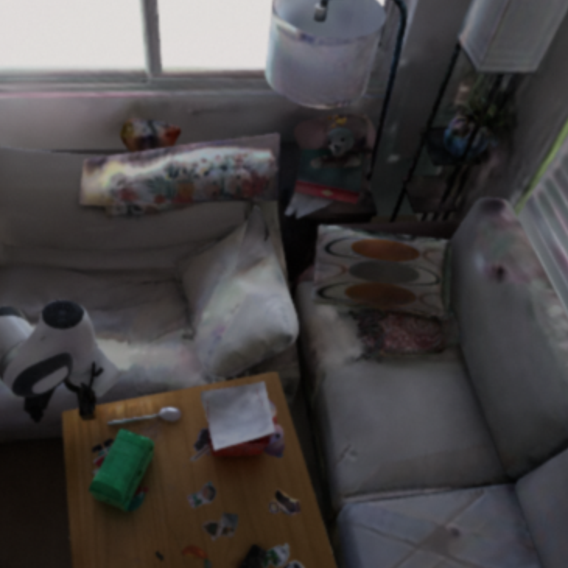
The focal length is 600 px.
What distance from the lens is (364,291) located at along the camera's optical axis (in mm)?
2117

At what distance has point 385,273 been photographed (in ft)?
6.942

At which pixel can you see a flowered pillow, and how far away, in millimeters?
(223, 162), 2146 millimeters

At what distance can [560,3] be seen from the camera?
1.930 metres

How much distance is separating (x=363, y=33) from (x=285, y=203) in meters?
0.657

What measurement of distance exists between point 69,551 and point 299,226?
4.745 feet

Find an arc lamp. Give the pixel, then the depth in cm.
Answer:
(329,13), 209.4 cm

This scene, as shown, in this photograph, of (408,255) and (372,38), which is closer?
(372,38)

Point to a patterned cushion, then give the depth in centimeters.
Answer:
(383, 268), 211.7 centimeters

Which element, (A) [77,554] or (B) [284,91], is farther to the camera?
(B) [284,91]

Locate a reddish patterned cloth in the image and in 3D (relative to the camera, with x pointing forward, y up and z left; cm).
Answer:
[422, 340], at (212.5, -19.5, -48.0)

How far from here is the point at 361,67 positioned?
191.9cm

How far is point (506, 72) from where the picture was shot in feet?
6.912

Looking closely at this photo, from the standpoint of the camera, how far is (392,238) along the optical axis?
7.119 ft

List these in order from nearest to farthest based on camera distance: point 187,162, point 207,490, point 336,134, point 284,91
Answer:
point 207,490
point 284,91
point 187,162
point 336,134

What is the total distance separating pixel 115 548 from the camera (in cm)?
115.7

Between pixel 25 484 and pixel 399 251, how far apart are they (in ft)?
5.139

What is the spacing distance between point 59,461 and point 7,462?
0.616 ft

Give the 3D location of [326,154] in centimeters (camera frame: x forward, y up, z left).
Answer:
(246.8, 52.3, -16.8)

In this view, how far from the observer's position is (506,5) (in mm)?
1904

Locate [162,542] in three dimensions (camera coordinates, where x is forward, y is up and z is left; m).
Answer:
(1.175, -0.511, 0.241)
